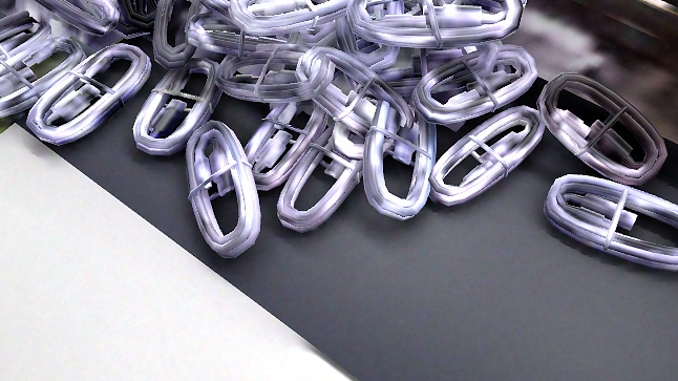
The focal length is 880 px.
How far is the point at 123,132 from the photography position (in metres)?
0.46

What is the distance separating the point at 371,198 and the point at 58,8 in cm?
20.0

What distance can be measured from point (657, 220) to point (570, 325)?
0.07 m

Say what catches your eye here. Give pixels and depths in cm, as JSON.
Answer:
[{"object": "loose white cable", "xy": [43, 128], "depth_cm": 45.0}]

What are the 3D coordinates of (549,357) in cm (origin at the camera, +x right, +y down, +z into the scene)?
(8.8, 7.0, 36.7)

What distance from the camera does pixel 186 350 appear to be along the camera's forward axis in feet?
1.25

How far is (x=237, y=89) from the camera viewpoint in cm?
44.1

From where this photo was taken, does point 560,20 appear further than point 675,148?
Yes

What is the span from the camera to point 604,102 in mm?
408

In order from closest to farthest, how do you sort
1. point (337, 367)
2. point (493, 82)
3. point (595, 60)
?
1. point (337, 367)
2. point (493, 82)
3. point (595, 60)

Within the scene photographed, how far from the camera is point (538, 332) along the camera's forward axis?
375mm

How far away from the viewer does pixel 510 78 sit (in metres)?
0.43

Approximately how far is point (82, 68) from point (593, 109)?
0.886 feet

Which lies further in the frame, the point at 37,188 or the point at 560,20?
the point at 560,20

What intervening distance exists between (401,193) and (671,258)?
125 millimetres

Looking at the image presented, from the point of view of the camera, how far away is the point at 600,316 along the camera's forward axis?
0.38 metres

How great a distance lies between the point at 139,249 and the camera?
1.356 ft

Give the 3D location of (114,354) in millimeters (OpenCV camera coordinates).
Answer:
(-97, 71, 381)
